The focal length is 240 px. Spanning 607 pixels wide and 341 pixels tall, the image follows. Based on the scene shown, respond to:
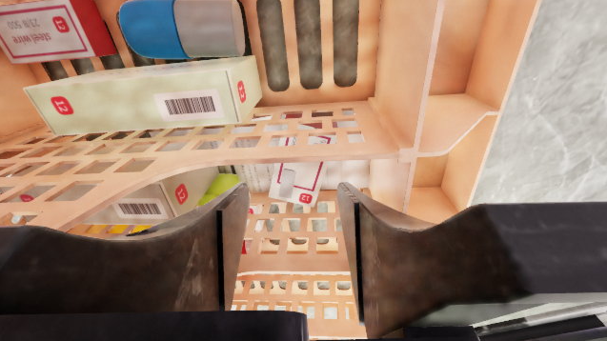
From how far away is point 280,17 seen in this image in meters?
0.158

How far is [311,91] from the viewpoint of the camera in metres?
0.177

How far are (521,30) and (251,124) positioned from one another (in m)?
0.151

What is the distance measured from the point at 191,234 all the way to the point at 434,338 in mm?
79

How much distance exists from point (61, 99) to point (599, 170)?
38.3 cm

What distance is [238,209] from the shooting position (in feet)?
0.416

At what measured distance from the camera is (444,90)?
17.1cm

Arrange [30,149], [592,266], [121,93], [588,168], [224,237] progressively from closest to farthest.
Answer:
[592,266], [224,237], [121,93], [30,149], [588,168]

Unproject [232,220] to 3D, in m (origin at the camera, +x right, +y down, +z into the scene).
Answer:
(-0.034, 0.024, 0.116)

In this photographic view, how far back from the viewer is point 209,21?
0.137m

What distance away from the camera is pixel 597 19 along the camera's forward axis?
5.84 inches

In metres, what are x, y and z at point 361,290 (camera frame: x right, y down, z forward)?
(0.026, 0.054, 0.110)

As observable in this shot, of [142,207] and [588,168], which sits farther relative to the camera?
[588,168]

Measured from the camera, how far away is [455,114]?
0.138 m

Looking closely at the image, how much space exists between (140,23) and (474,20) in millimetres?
199

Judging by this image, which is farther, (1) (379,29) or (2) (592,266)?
(1) (379,29)

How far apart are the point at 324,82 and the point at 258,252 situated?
0.172 meters

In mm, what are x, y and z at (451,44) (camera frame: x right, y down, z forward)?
(95, -81, 156)

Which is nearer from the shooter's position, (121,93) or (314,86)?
(121,93)

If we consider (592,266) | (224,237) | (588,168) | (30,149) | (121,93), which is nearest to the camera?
(592,266)

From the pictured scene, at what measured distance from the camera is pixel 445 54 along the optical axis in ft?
0.523

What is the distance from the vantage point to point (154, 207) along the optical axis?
0.500 ft

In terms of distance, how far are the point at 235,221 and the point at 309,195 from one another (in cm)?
8.2
